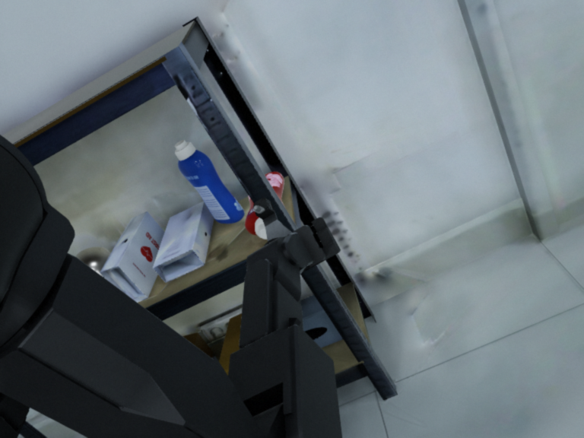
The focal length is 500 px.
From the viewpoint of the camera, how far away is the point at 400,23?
119.5 cm

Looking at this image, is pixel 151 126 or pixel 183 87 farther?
pixel 151 126

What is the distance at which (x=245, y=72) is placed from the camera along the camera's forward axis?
1221mm

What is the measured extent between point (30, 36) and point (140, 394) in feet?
3.52

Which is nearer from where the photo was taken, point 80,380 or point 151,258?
point 80,380

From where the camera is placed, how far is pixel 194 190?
53.81 inches

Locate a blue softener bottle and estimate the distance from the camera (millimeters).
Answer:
(208, 190), 1196 millimeters

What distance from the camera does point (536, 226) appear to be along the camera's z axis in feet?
4.80

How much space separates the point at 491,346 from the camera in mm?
1295

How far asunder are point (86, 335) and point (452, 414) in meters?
1.09

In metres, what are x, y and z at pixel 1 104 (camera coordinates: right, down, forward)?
(-0.701, -0.276, 1.210)

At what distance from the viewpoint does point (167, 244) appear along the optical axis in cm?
120.7

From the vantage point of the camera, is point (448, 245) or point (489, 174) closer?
point (489, 174)

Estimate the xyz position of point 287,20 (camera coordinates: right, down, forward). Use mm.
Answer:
(-10, -462, 1171)

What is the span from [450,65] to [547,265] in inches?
24.67

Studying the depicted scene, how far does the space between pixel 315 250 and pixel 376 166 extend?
2.045 feet

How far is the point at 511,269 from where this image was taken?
146.0cm

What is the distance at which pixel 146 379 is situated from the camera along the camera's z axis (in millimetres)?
354
